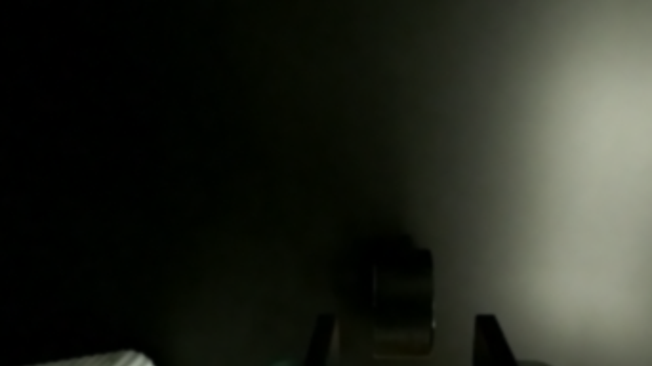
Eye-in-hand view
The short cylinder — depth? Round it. 20 cm
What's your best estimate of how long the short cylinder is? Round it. 5 cm
